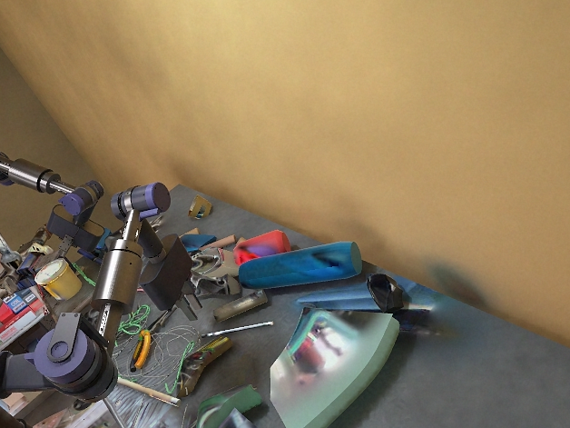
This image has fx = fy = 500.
quick q: the yellow tub at pixel x=60, y=288 under 800 millimeters from the cam?
Answer: No.
What is the distance between the curved brown block at pixel x=202, y=355 and the blue cylinder at pixel x=345, y=260, measured point to point, in mm? Number only.
Answer: 396
The spot at pixel x=7, y=359 is how far from the camera, in mm? Number only.
Answer: 765
What's the distance from my viewpoint to the orange handled pliers at pixel x=142, y=345, in mm? Number only.
Answer: 1309
Determine the distance from the yellow tub at pixel x=60, y=288 to the orange handled pliers at pixel x=142, y=345. I need it in mm. Number only.
Answer: 513
How much is the distance from the spot at pixel x=64, y=9 to the pale green container at pixel x=353, y=347, in mm? Number only.
Answer: 1637
How far back from the lens is the blue cylinder at pixel x=345, y=260, in mm? Number only.
Answer: 1148
